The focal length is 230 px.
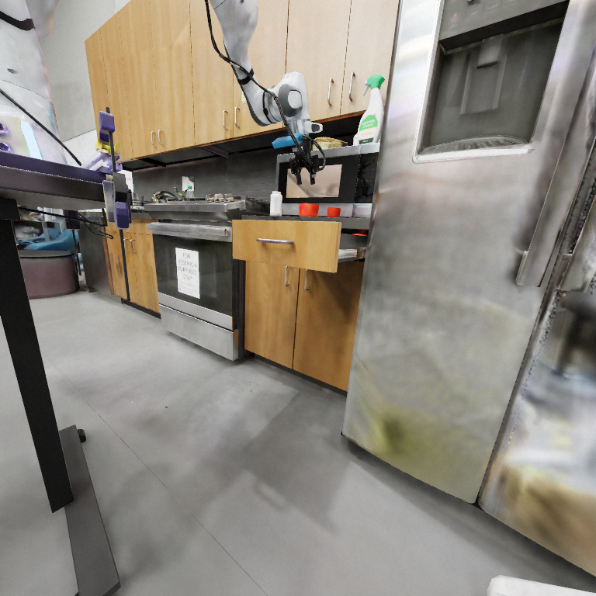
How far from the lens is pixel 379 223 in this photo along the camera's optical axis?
25.70 inches

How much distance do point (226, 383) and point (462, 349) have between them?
1.055 meters

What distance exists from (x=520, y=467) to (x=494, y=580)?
23.8cm

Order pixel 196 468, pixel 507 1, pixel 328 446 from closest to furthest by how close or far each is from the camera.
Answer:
pixel 507 1, pixel 196 468, pixel 328 446

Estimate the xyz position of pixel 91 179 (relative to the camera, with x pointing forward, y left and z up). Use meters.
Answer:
(0.372, 0.331, 0.190)

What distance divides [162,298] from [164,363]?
1.630 ft

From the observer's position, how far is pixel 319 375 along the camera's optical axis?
1132mm

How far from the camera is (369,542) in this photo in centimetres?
61.4

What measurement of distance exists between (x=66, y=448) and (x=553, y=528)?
4.474ft

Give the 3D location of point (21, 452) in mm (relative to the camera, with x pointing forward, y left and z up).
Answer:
(784, 937, -522)

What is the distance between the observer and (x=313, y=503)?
2.283 ft

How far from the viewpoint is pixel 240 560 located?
0.563 meters

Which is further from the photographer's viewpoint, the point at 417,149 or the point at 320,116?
the point at 320,116

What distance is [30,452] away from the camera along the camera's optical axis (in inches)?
30.85

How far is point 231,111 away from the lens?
1465 mm

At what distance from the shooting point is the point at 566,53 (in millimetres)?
422

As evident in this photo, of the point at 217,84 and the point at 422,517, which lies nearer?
the point at 422,517
